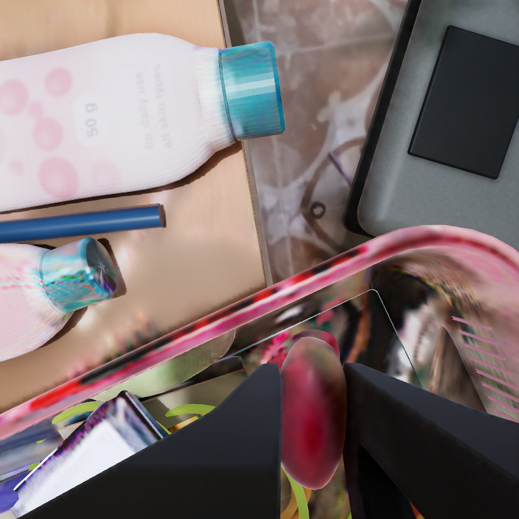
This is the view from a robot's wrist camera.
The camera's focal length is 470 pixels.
Prompt: to reach the blue pencil do the jaws go right? (Y/N)
Response: N

Prompt: What is the depth gap between the gripper fingertips and the blue pencil, along the approach direction only? Reply in plain English.
Response: Measured along the approach axis, the fingertips are short of the blue pencil by 77 mm.

